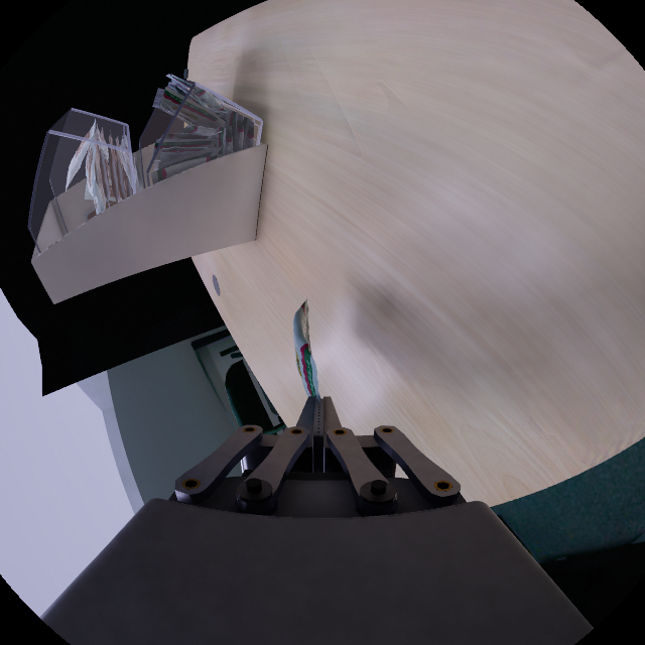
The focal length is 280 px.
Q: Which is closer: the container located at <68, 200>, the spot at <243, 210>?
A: The container located at <68, 200>
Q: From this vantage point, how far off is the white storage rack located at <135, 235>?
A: 22.4cm
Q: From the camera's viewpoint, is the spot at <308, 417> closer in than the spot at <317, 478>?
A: No
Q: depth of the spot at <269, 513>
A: 7.1cm
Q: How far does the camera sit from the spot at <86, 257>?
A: 20.0cm
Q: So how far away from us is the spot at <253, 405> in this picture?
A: 145.7cm
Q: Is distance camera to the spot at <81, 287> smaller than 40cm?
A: Yes
